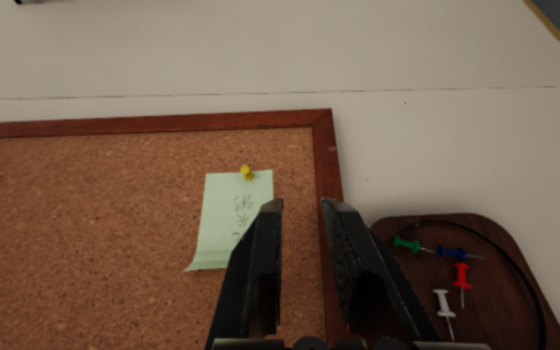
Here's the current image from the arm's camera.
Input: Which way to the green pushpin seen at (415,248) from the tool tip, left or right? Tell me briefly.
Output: Pretty sure it's right.
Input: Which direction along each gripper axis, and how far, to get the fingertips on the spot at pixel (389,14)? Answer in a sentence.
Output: The gripper should go 4.8 inches to the right, 4.8 inches up and 9.6 inches forward.
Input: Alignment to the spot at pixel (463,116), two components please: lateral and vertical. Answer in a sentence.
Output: The move is 6.0 inches to the right and 0.9 inches up.
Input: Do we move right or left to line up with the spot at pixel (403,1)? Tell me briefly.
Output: Pretty sure it's right.
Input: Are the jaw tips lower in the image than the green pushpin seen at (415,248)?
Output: No.
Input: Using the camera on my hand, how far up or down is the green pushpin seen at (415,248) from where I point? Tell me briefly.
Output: It's 1.4 inches down.
